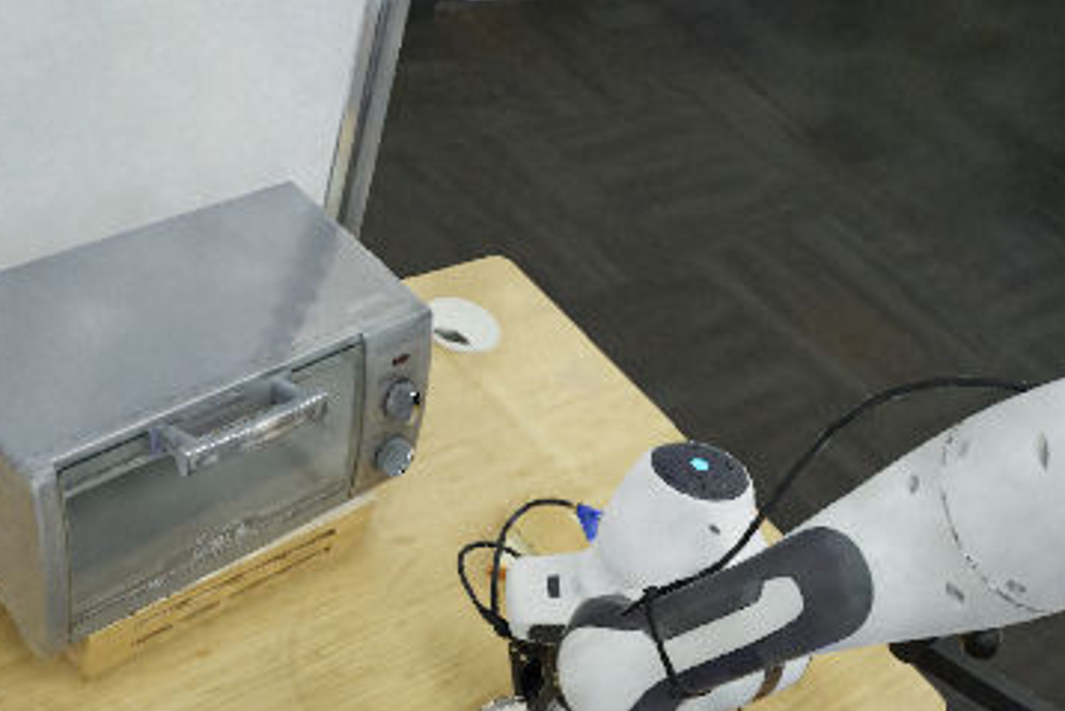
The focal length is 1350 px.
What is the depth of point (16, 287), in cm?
101.6
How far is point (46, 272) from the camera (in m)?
1.04
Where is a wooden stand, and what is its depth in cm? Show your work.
Position in the image: (310, 539)
Endpoints: (68, 665), (371, 514)
Size in pixels = √((371 − 68)² + (665 − 514)²) = 339 px
Real size ≈ 30.2 cm
Distance from the camera = focal length × real size / size in pixels = 1350 × 30.2 / 339 = 120.3 cm
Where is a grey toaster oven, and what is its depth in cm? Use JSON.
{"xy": [52, 489], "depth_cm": 92.2}
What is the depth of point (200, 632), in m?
1.16
